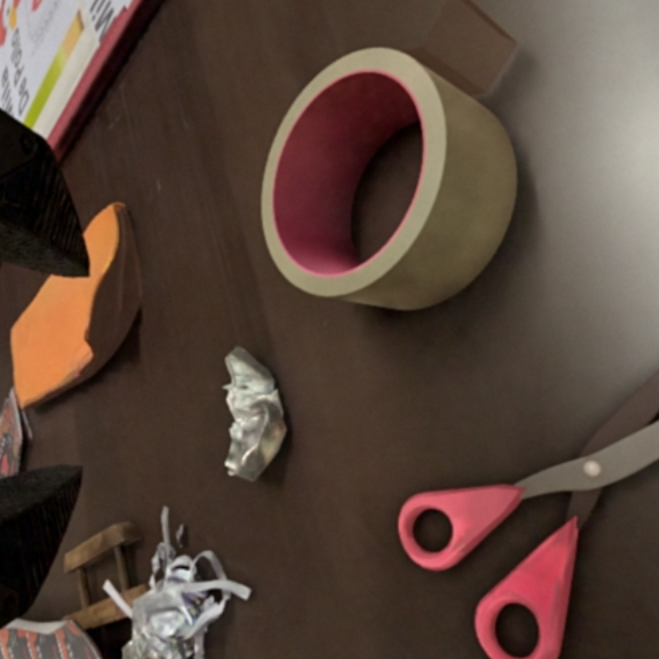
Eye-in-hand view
Let me know how far beyond the tape roll at (419,256) the folded orange cloth at (64,335) sits along the viewing direction.
A) 28 cm
B) 16 cm
A) 28 cm

What's the depth of the spot at (303,471) in this frame?
A) 29 cm
B) 49 cm
A) 29 cm

Which is the far one, the pink handled scissors at (540,576) or the spot at (312,451)?
A) the pink handled scissors at (540,576)
B) the spot at (312,451)
B) the spot at (312,451)

Q: distance between the folded orange cloth at (64,335) and the pink handled scissors at (540,576)?
A) 26 cm
B) 42 cm
C) 16 cm
B) 42 cm

Range to the spot at (252,55)?
A) 77 cm
B) 16 cm
C) 35 cm
C) 35 cm

What's the front-to-back distance from the spot at (522,268) to the spot at (374,195), relative to the camera?
A) 3 cm
B) 5 cm
B) 5 cm

Taking the spot at (539,202) as the reference, how far behind it is the spot at (99,7) in depth?
A) 25 cm
B) 37 cm
A) 25 cm

Kindly provide the distance between the spot at (252,55) and the spot at (374,195).
A) 14 cm
B) 34 cm
C) 22 cm
D) 9 cm
A) 14 cm

